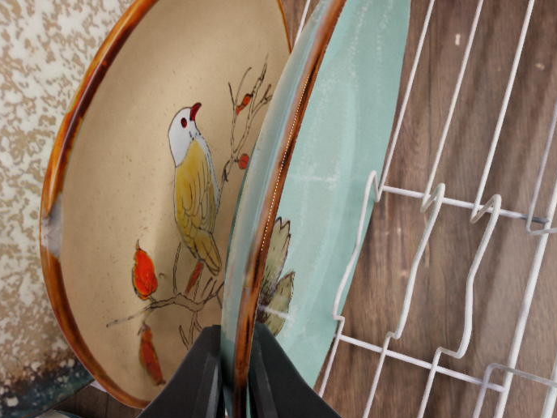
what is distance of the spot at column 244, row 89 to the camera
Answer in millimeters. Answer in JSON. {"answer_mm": 178}
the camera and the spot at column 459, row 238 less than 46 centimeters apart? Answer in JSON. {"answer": true}
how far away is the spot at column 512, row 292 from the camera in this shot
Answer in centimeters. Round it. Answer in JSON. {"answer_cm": 24}
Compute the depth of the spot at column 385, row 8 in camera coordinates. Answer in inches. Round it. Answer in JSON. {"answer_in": 6}
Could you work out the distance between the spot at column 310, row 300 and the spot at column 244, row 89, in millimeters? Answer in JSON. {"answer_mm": 125}
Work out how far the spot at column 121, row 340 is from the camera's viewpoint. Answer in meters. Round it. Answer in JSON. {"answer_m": 0.11}
